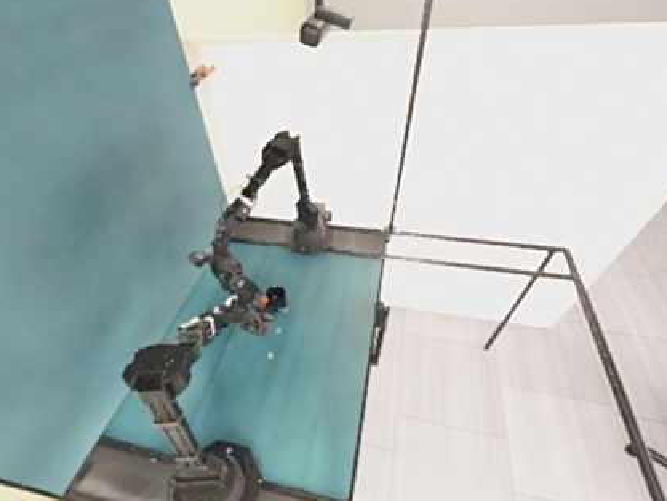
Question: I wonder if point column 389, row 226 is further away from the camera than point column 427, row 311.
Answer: no

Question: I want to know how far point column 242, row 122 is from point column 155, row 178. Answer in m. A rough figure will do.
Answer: ~0.6 metres

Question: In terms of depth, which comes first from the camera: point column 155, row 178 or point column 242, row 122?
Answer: point column 155, row 178

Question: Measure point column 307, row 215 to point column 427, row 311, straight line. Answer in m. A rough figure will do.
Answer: ~1.2 metres

